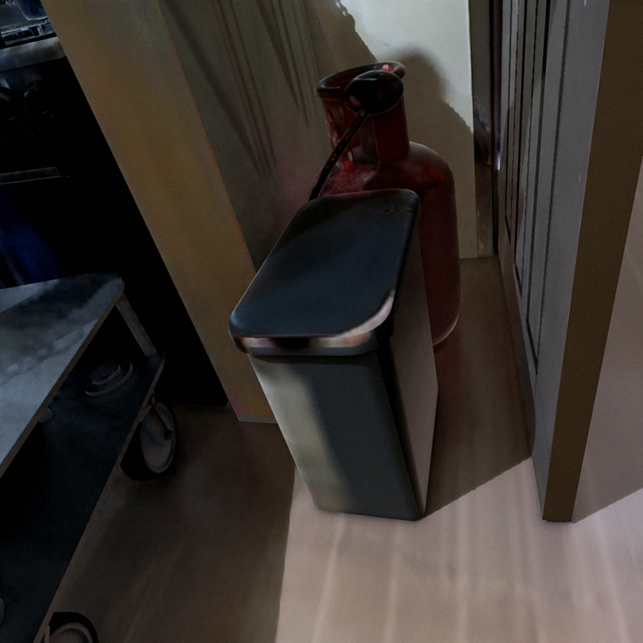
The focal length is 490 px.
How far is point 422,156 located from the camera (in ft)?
2.94

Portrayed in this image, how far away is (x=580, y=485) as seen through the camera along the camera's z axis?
0.79 metres

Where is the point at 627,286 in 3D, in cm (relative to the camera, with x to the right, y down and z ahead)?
(71.1, -8.1, 113.4)

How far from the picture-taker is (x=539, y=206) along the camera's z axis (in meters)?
0.67

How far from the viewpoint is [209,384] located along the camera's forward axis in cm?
105.2

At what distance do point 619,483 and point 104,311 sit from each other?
2.763 ft

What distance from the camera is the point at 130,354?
90.7cm

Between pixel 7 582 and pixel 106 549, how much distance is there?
32.8cm

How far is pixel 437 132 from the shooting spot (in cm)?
118.4

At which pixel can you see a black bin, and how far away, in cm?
[326,345], 54.7 cm

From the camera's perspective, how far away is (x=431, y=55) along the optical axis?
1.08 m

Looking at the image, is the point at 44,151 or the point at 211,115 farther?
the point at 44,151

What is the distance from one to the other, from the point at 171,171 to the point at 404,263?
0.36 m

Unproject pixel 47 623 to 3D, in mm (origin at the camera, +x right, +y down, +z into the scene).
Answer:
(-304, 335, 541)

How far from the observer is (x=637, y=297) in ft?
3.60

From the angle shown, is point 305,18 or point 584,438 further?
point 305,18

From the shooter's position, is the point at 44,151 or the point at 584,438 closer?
the point at 584,438

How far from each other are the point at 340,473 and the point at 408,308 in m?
0.27
